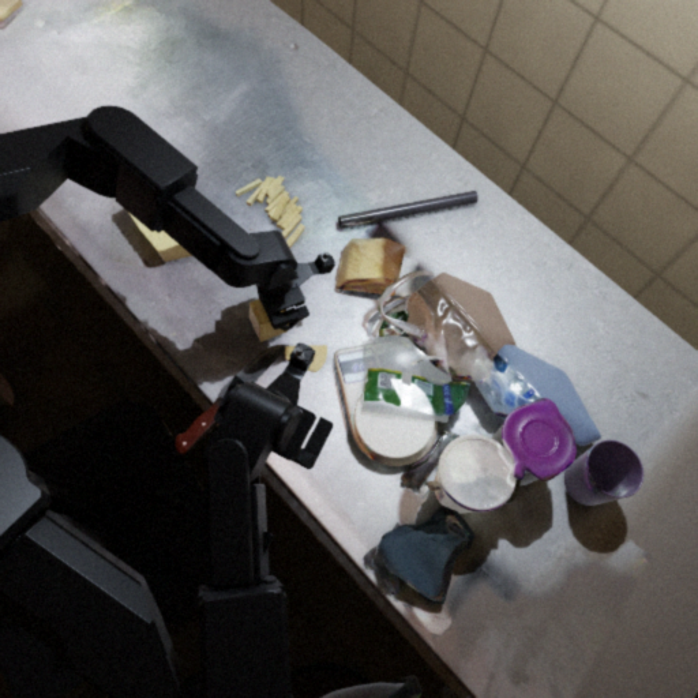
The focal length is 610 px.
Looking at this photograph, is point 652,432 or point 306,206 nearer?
point 652,432

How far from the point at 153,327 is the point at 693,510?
1.019 meters

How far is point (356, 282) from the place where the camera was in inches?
46.08

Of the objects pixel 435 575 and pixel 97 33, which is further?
pixel 97 33

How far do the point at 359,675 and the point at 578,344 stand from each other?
1148 mm

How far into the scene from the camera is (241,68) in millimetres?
1418

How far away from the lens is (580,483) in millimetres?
1007

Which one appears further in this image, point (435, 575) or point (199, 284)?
point (199, 284)

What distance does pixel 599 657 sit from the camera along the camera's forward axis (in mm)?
961

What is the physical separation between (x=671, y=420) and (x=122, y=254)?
109.1 cm

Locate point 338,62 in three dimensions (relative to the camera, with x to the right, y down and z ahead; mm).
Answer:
(-24, -681, 1450)

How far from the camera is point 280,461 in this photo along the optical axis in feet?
3.439

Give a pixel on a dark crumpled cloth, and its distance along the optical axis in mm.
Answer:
[450, 537], 973 mm

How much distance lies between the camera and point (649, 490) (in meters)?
1.079

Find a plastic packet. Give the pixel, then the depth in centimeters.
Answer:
[391, 378], 108.1 centimeters

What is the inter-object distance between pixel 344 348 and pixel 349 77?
0.706m

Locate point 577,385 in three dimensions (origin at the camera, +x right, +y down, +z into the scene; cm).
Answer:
(43.0, 6.8, 115.2)

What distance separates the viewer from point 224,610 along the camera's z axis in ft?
1.948

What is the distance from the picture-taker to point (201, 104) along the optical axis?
1364 millimetres

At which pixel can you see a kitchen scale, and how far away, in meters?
[387, 431], 1.046 meters
